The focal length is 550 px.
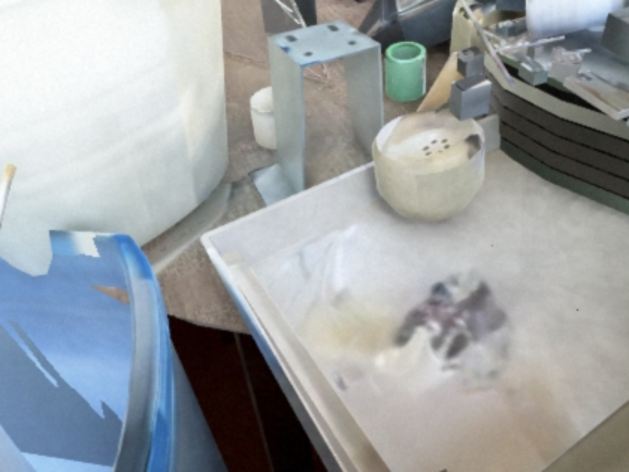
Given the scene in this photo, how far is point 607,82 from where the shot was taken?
0.253m

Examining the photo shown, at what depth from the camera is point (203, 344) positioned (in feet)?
3.810

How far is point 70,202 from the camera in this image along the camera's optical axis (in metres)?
0.264

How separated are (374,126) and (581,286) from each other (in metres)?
0.145

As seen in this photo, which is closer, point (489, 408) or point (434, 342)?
point (489, 408)

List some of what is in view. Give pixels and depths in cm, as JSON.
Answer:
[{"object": "green pipe fitting", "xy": [413, 84], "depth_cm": 38.7}, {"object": "shallow plastic tray", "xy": [480, 351], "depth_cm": 24.5}, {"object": "grey metal bracket", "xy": [321, 41], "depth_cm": 29.3}]

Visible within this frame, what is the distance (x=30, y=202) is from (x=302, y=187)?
0.142 m

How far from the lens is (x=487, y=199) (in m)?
0.312

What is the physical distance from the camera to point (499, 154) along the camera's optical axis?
33.9cm

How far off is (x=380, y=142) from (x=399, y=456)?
0.509ft

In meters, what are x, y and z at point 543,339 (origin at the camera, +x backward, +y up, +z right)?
(-0.246, -0.046, 0.101)

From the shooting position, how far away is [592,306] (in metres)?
0.256

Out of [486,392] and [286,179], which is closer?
[486,392]

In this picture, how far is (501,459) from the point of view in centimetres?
21.1

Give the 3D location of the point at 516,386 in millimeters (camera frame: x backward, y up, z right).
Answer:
(-232, -62, 84)

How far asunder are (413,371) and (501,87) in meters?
0.178

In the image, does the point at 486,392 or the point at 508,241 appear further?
the point at 508,241

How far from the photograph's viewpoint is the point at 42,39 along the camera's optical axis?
0.206 meters
